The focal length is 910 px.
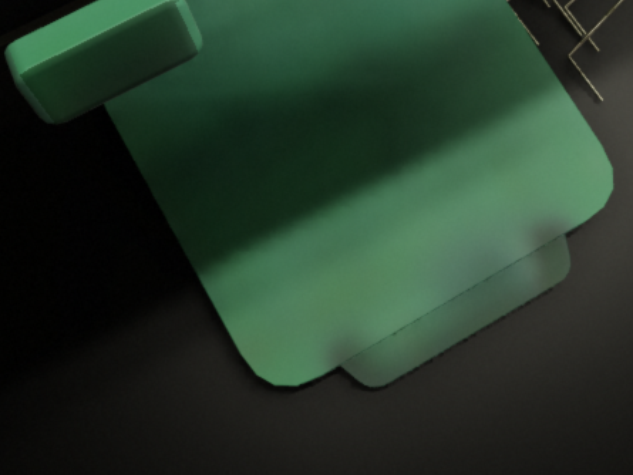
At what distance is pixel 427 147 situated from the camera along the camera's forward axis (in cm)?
14.2

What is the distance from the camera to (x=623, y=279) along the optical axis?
14.2cm

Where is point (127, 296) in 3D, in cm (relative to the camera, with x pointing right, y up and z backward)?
(-3.0, -0.9, -14.3)

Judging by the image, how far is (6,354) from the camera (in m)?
0.142

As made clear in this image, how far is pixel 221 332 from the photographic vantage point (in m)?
0.142

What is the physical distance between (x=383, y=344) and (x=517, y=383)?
0.84 inches

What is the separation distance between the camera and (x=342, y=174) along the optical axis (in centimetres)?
14.1

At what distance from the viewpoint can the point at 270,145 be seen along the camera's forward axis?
14.2 centimetres

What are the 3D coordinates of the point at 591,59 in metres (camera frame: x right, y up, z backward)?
(0.045, 0.029, -0.148)

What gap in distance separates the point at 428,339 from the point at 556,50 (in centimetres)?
5.2

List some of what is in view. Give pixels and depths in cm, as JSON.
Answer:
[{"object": "mint green phone stand", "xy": [332, 215], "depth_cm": 14.0}]

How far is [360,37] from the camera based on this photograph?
0.145 meters

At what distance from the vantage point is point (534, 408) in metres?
0.139

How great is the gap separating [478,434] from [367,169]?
0.143 feet
